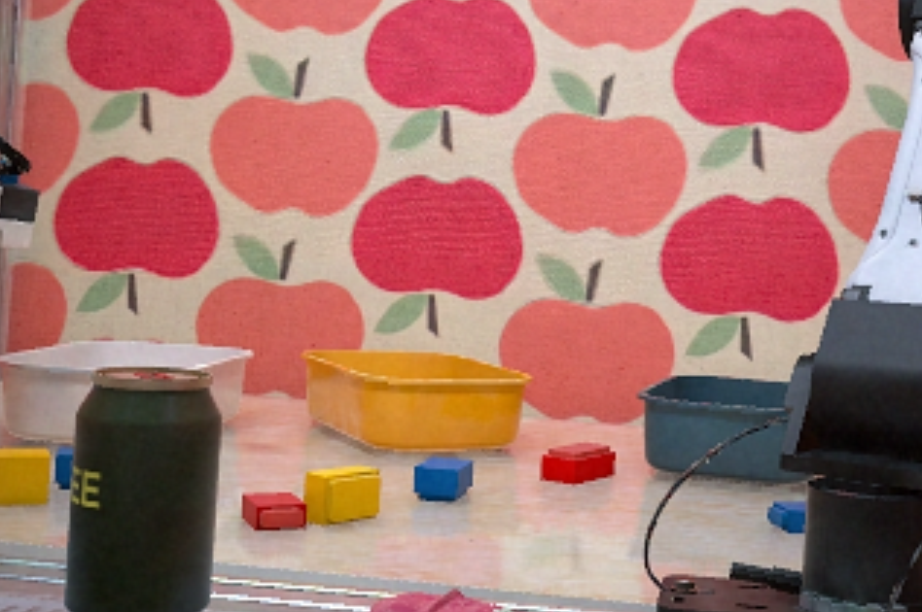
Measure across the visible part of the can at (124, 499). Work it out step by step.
True size ≈ 6.3 cm
Edge pixels: (70, 496), (215, 505)
Size in pixels = √((215 - 70)² + (505 - 496)²) = 145 px
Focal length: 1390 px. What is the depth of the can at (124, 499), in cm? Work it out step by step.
Distance from the camera = focal length × true size / size in pixels = 1390 × 6.3 / 145 = 60.4 cm
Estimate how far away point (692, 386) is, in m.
1.349
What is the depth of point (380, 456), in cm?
117.0
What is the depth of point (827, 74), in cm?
148.5
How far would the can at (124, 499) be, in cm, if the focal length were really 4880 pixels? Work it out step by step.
Distance from the camera = focal length × true size / size in pixels = 4880 × 6.3 / 145 = 212.0 cm
